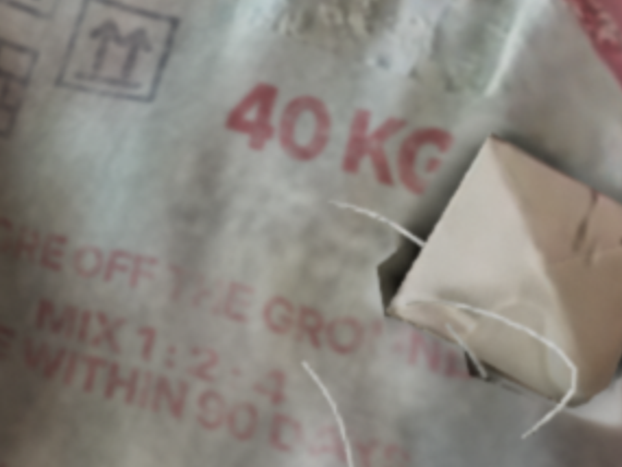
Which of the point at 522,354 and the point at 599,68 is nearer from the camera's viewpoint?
the point at 522,354

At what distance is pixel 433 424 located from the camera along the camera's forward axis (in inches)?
10.32

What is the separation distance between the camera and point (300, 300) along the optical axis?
0.283 m

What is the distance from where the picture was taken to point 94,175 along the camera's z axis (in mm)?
302

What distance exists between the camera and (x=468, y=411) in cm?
25.6

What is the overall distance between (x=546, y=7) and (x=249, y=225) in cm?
13.3

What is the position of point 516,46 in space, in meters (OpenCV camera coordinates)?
(0.073, -0.067, 0.299)

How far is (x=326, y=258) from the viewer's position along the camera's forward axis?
28.8 cm

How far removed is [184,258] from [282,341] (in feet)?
0.146

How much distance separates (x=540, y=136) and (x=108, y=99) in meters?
0.158

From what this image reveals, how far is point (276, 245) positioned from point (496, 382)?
3.29 inches

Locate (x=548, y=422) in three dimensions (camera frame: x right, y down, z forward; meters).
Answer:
(0.068, 0.054, 0.244)

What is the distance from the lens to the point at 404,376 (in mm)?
261

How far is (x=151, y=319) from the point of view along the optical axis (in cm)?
28.2

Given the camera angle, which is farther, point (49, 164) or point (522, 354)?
point (49, 164)

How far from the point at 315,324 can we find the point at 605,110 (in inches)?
4.98

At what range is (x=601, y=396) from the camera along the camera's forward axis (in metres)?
0.259

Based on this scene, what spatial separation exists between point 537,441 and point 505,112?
11.3 centimetres

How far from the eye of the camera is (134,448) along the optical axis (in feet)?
0.911

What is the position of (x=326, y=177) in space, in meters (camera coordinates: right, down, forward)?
(0.005, -0.020, 0.293)
